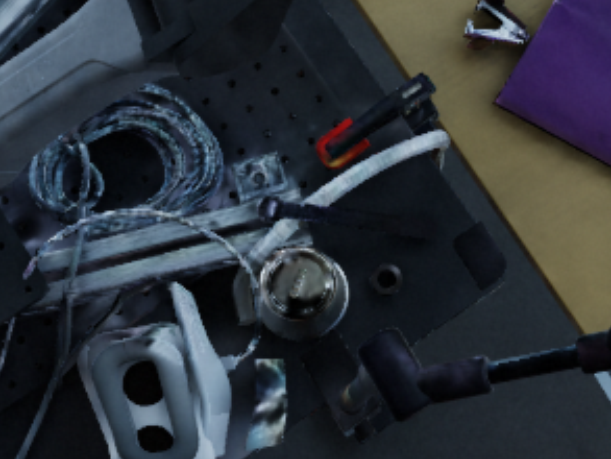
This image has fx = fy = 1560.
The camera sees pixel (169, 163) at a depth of 125 centimeters.
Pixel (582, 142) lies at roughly 137 centimeters from the camera.
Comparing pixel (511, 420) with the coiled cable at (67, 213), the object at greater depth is pixel (511, 420).
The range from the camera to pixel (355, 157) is 125 centimeters.
